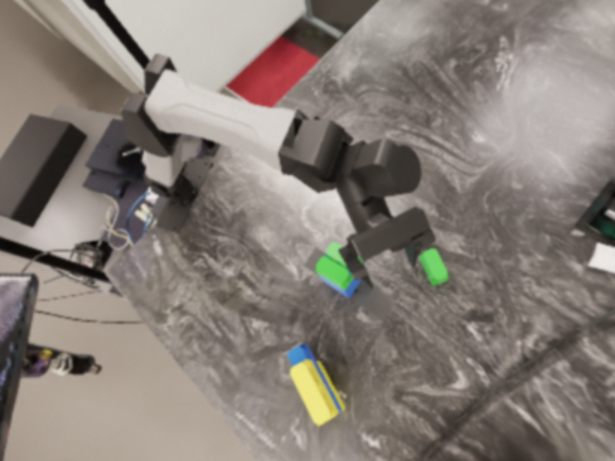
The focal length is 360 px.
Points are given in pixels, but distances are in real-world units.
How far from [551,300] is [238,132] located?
0.613 m

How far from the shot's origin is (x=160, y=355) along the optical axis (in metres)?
1.797

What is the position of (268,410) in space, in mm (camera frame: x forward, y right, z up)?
(672, -71, -342)

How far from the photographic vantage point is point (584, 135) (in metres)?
0.727

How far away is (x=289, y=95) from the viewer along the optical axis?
3.093 feet

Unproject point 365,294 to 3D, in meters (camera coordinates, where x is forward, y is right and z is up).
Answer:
(0.710, 0.120, -0.129)

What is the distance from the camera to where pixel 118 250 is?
1163 mm

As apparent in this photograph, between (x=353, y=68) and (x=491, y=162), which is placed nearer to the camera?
(x=491, y=162)

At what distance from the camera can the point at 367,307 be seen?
69.9 centimetres

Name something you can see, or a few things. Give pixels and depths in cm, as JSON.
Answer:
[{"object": "dark rectangular box", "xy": [39, 156], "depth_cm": 127.7}, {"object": "yellow toy block", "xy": [306, 374], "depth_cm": 55.3}]

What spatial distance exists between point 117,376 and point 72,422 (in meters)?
0.289

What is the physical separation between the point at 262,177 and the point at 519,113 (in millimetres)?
600

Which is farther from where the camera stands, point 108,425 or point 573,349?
point 108,425

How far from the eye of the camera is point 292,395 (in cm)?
67.2

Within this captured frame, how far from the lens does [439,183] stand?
76.1 cm

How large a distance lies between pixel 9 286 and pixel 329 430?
0.528 meters

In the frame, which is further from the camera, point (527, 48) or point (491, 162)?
point (527, 48)

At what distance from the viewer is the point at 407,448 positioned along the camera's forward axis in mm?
597
